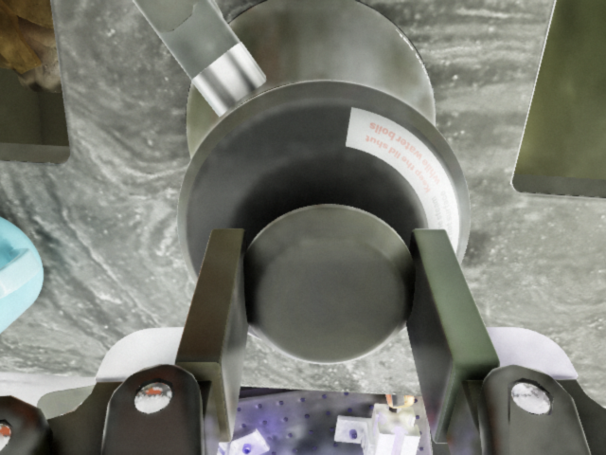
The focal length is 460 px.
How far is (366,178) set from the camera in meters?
0.11

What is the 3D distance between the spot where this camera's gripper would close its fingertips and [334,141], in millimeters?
29

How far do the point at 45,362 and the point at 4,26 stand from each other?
0.31 metres

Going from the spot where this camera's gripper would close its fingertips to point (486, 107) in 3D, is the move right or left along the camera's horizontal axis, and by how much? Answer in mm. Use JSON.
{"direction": "right", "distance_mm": 112}

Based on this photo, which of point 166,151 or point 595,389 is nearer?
point 166,151

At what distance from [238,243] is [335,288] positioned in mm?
22

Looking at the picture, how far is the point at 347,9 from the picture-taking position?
0.23 meters

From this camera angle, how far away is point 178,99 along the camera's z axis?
295 mm

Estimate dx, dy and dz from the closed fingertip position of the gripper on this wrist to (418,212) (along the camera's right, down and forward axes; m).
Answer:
(0.023, -0.012, 0.007)

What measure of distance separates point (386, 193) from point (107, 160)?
0.832 ft

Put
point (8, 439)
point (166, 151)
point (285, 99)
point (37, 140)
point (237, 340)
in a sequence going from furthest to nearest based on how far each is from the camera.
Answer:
1. point (37, 140)
2. point (166, 151)
3. point (285, 99)
4. point (237, 340)
5. point (8, 439)

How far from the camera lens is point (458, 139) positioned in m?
0.30

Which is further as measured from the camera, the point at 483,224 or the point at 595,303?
the point at 595,303

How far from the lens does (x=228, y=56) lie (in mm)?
147

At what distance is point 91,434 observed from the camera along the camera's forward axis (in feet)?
0.20

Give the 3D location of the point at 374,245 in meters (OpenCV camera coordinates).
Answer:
(0.014, 0.003, 0.089)

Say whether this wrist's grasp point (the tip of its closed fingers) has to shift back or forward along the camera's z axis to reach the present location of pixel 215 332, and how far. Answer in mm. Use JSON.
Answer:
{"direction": "back", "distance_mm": 33}

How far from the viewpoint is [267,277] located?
92 mm

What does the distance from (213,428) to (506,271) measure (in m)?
0.31

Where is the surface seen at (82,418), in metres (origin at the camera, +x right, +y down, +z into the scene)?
(-0.030, 0.026, 0.064)

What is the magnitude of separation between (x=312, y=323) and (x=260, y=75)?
92 mm

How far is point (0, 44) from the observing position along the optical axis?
0.44 metres

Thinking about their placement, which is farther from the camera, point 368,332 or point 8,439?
point 368,332

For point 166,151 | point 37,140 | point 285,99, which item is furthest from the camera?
point 37,140

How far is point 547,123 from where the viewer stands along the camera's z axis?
68.7 cm

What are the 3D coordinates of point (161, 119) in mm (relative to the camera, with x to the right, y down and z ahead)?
(-92, -70, 300)

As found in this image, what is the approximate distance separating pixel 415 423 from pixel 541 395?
53.3 centimetres
